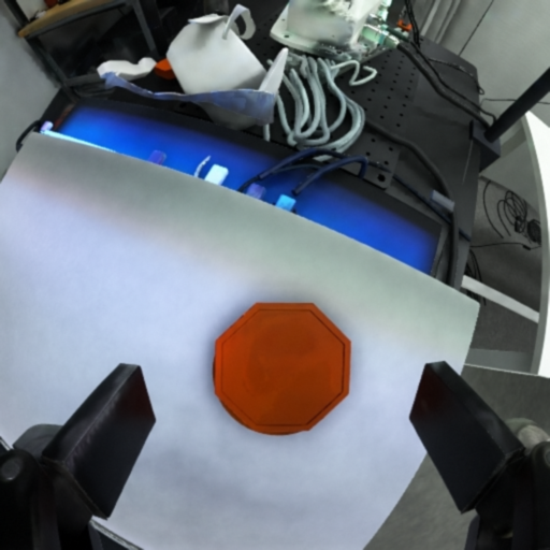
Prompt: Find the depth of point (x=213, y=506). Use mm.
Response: Approximately 115 mm.

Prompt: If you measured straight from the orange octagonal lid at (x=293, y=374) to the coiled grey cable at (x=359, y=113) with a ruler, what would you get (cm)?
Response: Estimated: 30.8 cm.

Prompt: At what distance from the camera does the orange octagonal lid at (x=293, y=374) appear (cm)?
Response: It's about 12.1 cm away.

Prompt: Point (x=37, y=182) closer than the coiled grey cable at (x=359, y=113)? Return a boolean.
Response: True

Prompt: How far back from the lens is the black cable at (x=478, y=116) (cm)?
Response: It's 29.7 cm away.

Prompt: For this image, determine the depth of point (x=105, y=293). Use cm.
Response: It's 13.6 cm away.

